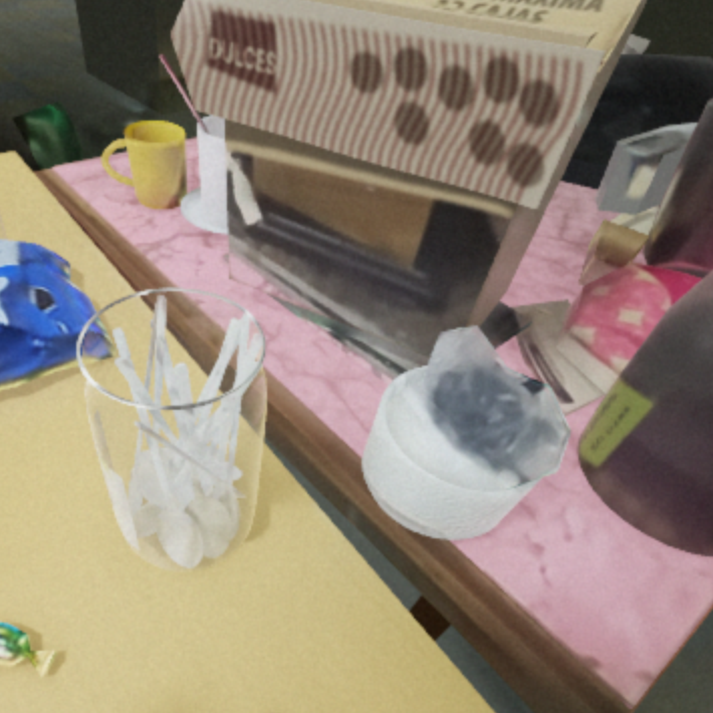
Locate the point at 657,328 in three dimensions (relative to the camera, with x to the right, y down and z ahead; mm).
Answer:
(182, -10, 381)

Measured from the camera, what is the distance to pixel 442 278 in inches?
16.26

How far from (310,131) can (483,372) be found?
0.198 meters

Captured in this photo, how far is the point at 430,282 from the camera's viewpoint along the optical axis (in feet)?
1.373

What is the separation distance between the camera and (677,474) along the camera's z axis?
359mm

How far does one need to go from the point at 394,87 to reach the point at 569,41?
86 mm

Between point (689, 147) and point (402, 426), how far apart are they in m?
0.503

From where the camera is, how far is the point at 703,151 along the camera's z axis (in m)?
0.632

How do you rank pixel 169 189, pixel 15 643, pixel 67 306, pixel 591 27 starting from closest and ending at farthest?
pixel 15 643, pixel 591 27, pixel 67 306, pixel 169 189

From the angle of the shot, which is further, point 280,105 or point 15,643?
point 280,105

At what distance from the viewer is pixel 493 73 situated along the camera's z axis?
314 millimetres

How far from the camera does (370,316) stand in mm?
459

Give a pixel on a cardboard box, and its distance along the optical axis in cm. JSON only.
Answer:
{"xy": [376, 113], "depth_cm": 34.3}

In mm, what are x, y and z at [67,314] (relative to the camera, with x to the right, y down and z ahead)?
(-249, -35, 394)

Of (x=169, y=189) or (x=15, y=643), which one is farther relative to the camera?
(x=169, y=189)

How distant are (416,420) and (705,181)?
1.499 ft

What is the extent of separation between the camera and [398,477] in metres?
0.338

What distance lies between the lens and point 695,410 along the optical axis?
0.342 m
